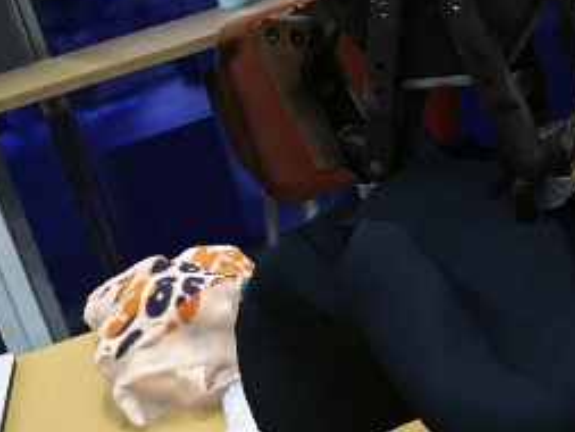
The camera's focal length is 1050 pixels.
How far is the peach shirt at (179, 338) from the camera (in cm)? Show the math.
Real size ≈ 10.6 cm
Edges: (161, 256), (195, 411)
Size in the image = √((195 - 161)² + (411 - 256)²) = 159 px
Distance from the camera = focal length · real size / size in the image = 1050 · 10.6 / 159 = 70.0 cm
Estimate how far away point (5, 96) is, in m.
2.18
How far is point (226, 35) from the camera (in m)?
2.16
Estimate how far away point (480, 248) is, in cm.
35.9
